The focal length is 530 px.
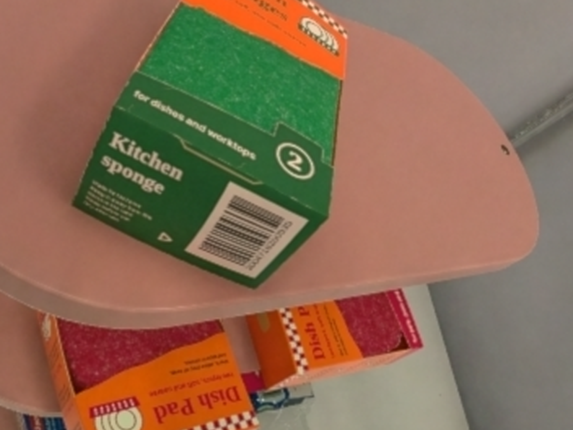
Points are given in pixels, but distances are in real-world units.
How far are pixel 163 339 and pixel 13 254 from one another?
0.165 m

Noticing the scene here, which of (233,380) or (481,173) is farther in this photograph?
(481,173)

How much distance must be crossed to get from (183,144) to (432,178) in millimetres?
190

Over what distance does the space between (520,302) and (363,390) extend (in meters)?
0.275

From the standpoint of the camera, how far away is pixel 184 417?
0.276 metres

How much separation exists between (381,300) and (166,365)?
19.1 cm

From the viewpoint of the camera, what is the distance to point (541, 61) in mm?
615

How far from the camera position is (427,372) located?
2.386ft

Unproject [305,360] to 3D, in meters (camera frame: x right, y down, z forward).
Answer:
(0.011, 0.095, 0.338)

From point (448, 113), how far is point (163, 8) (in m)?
0.211

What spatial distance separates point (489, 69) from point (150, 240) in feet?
1.886

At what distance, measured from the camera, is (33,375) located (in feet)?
0.904

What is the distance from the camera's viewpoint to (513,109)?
0.705 metres

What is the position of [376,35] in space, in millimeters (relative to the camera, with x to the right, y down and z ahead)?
(60, -128, 356)

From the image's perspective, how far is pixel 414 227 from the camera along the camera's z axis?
25.7 cm

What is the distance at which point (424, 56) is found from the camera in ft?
1.266

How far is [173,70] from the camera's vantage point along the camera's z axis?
151 millimetres

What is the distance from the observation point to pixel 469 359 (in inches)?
30.51

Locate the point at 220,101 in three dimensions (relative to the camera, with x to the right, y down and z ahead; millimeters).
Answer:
(-20, -33, 154)
